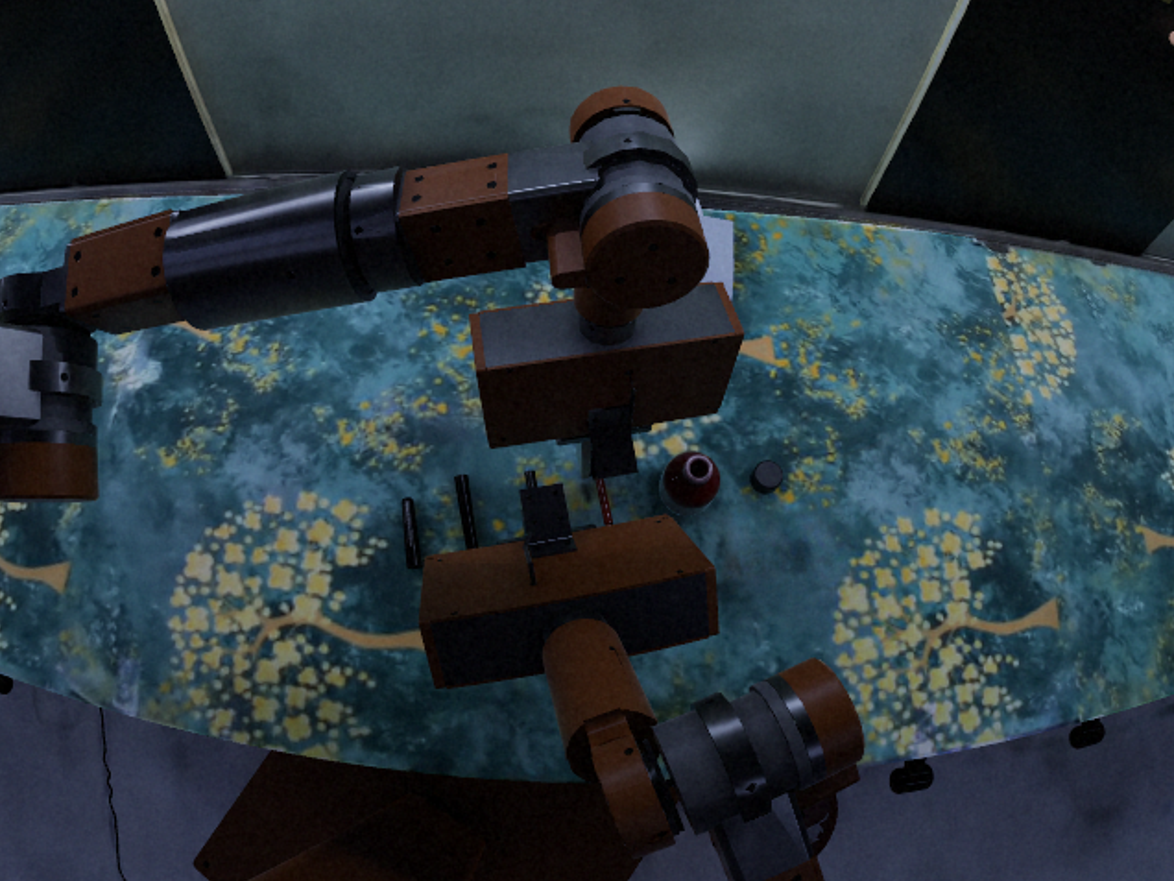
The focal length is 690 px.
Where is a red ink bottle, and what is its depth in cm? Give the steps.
Pixel: (693, 468)
Opposite edges: (668, 462), (709, 503)
Apparent size = √((709 - 668)² + (503 - 462)²) = 58 px
Physical size ≈ 4.5 cm
Distance from the camera = focal length × physical size / apparent size = 690 × 4.5 / 58 = 53.5 cm
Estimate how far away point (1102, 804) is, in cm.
102.5
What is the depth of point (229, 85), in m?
0.588
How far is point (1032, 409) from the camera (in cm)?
59.8
